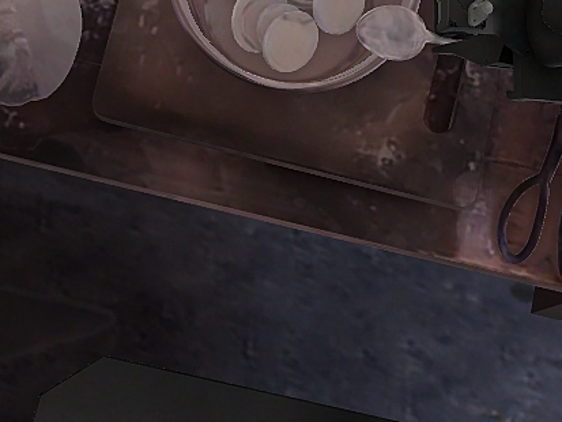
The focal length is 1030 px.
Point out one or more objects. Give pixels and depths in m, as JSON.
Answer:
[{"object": "spoon", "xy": [406, 34], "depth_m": 0.703}]

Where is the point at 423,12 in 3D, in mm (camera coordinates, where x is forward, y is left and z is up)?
(806, -113, 156)

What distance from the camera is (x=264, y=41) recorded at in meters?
0.747

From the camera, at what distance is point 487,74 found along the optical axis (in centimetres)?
80.0

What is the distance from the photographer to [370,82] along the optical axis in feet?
2.600

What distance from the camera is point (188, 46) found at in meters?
0.788

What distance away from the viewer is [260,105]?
0.783 metres

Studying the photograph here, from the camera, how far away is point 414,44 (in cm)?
71.0

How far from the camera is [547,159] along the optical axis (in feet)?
2.606

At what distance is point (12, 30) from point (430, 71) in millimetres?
318

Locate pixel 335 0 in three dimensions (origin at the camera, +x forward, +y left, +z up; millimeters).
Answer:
(761, -41, 156)

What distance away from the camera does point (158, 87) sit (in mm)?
780

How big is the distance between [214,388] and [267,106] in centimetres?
56.1
